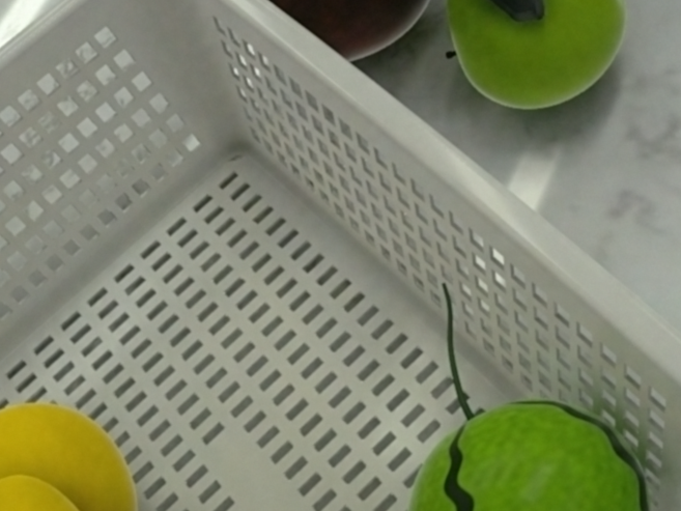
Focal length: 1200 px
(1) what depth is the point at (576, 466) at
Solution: Around 36.4 cm.
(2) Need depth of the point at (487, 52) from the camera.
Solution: Roughly 48.2 cm from the viewpoint.
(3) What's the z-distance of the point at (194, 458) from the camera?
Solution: The camera is 49.7 cm from the point at (194, 458).
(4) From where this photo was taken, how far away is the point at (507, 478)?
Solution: 36.4 cm.
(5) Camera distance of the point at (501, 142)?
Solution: Depth: 52.9 cm.
